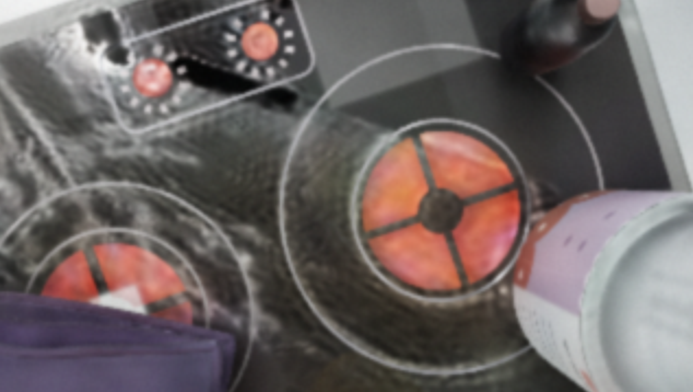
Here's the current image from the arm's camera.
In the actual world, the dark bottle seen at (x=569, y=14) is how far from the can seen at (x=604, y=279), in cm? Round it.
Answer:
about 7 cm
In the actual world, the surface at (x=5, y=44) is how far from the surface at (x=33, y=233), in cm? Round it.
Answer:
about 6 cm
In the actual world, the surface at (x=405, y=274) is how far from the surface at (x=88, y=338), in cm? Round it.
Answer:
about 10 cm
